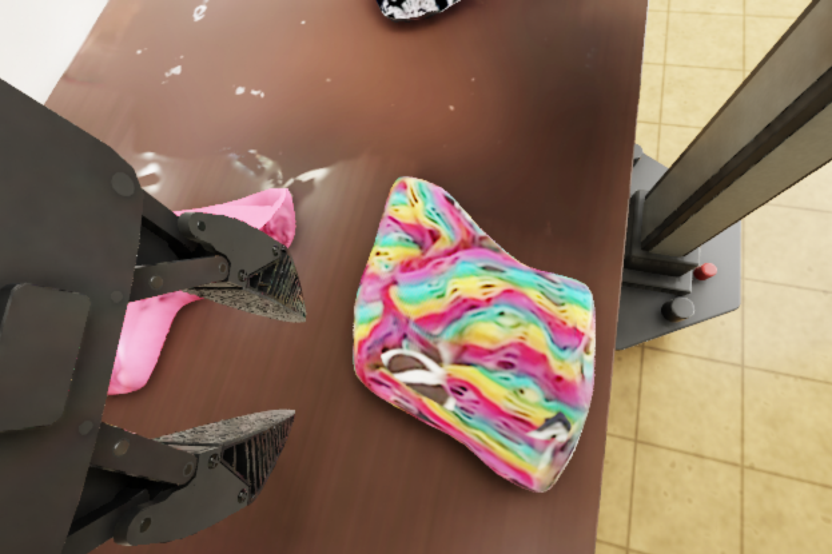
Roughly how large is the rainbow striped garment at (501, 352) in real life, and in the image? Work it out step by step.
True size ≈ 22.6 cm
Edges: (367, 264), (588, 409)
Apparent size = √((588 - 367)² + (409 - 264)²) = 264 px
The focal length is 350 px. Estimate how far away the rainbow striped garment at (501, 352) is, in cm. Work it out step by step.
Distance from the camera = focal length · true size / apparent size = 350 · 22.6 / 264 = 30.0 cm
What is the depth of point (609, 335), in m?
0.331
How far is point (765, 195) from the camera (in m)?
0.537
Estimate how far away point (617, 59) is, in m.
0.417
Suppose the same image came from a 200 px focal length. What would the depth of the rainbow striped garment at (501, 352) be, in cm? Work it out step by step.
Distance from the camera = focal length · true size / apparent size = 200 · 22.6 / 264 = 17.1 cm
